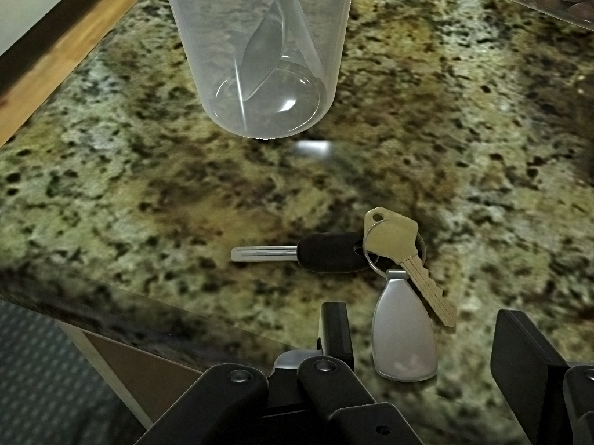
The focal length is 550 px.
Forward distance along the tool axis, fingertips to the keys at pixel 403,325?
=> Around 38 mm
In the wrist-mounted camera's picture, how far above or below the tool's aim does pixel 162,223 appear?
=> 14 mm up
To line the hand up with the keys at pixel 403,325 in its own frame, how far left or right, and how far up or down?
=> 2 mm right, then 15 mm down
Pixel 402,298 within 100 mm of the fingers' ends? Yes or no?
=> Yes
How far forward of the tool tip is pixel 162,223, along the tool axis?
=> Around 77 mm
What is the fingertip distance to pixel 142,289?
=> Around 114 mm
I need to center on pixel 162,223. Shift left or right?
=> Left
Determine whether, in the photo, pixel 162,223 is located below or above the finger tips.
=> Above
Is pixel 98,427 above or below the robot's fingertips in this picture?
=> Below
